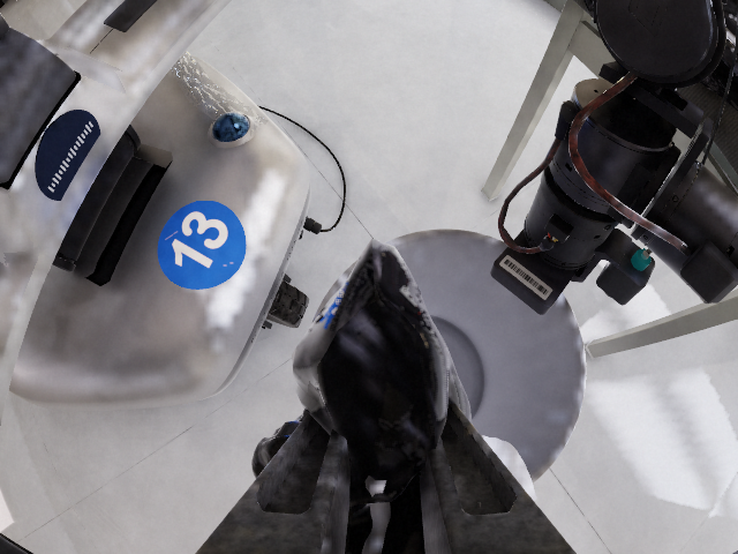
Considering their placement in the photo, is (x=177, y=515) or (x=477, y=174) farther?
(x=477, y=174)

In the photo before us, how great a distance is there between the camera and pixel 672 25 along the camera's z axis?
0.089 metres

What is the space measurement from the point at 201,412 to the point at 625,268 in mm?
608

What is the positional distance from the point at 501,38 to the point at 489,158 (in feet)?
1.326

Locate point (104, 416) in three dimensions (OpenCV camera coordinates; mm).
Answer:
(-489, 257, 554)

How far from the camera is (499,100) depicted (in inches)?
28.58

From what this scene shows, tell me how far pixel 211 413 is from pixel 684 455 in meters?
0.874

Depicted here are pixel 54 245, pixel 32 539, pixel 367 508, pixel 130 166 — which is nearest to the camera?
pixel 367 508

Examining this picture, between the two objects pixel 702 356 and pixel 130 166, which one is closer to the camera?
pixel 130 166

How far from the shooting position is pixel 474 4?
841 millimetres

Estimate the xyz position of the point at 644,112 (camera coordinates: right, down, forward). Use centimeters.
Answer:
(14.1, -8.4, 14.7)

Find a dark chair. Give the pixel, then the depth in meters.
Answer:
(569, 40), 0.308 meters

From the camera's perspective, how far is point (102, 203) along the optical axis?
13.94 inches

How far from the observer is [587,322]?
0.584m

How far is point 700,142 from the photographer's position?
113 millimetres

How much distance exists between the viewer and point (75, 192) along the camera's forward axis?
257 millimetres

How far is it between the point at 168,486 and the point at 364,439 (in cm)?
65.4

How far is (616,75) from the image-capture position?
0.425 feet
